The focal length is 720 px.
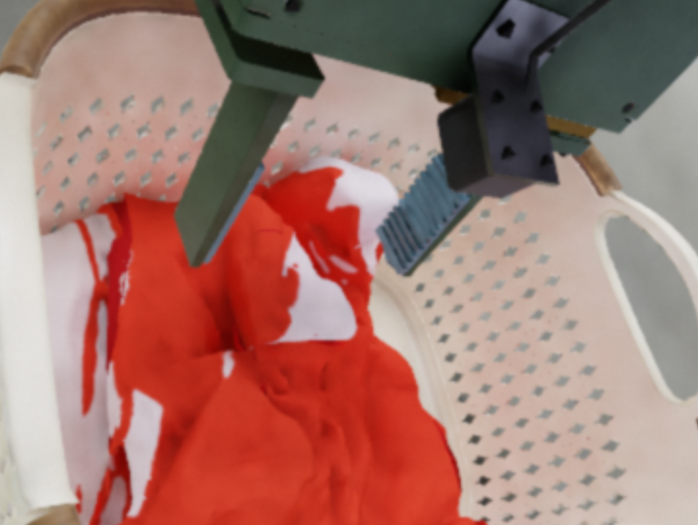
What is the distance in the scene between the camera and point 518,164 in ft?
0.626

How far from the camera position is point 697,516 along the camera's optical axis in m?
0.289

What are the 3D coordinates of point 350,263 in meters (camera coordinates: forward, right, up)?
(0.345, 0.001, -0.001)

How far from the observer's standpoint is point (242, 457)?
241 millimetres

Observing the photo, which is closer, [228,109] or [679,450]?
[228,109]

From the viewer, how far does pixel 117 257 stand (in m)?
0.315

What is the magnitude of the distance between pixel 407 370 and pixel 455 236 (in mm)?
91

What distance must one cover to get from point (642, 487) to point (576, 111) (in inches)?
7.22

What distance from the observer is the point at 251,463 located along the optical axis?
9.37 inches

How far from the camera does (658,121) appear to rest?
33.32 inches

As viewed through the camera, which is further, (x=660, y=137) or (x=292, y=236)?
(x=660, y=137)

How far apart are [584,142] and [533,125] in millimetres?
65

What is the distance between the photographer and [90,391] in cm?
28.7

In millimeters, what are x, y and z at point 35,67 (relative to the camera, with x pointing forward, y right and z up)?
(196, -85, 53)

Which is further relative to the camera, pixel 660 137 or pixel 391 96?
pixel 660 137

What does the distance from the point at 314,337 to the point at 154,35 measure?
0.124 metres

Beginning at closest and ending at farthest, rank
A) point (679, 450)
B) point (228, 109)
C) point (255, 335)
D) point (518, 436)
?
point (228, 109) → point (255, 335) → point (679, 450) → point (518, 436)

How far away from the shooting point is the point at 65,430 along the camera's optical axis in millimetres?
272

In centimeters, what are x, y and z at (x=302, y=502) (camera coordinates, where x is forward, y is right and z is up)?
(24.9, -1.6, -8.3)

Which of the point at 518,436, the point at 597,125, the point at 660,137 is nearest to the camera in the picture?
the point at 597,125

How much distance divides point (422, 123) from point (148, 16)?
15.1cm

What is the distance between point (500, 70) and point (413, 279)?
252mm

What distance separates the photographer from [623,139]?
2.520ft
